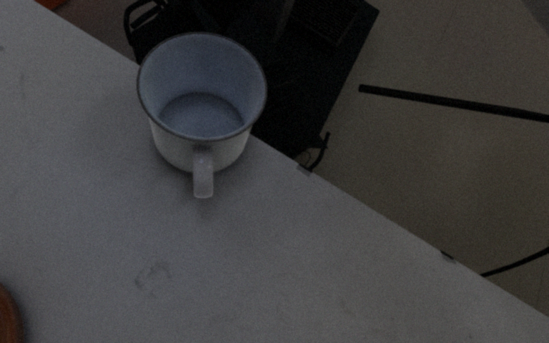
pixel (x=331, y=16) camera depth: 39.7 inches.
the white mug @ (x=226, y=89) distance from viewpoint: 14.7 inches.
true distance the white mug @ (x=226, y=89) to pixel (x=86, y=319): 10.2 inches.
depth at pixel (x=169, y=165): 14.1 inches.
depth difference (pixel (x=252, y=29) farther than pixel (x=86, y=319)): 20.2 inches.
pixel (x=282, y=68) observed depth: 33.7 inches.
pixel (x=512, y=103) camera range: 50.0 inches.
